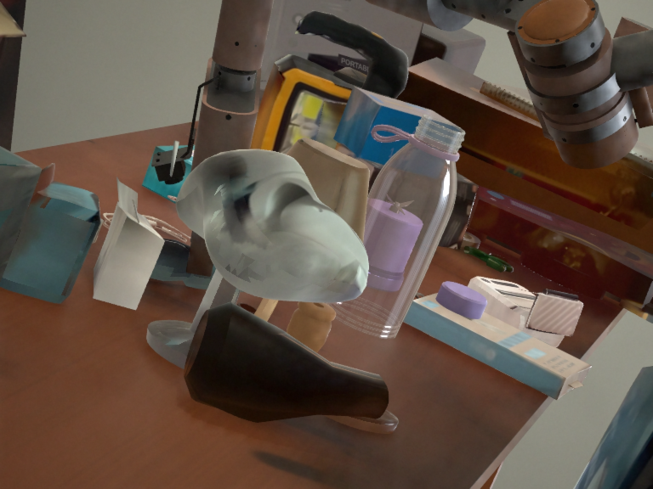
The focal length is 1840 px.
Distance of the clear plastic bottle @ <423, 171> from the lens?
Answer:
1.71 m
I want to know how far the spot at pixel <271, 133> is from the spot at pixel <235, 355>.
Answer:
0.86 m
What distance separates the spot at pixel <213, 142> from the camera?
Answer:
1.55 m
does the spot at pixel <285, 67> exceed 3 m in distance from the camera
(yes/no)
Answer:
No
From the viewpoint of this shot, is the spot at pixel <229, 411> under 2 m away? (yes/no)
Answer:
Yes
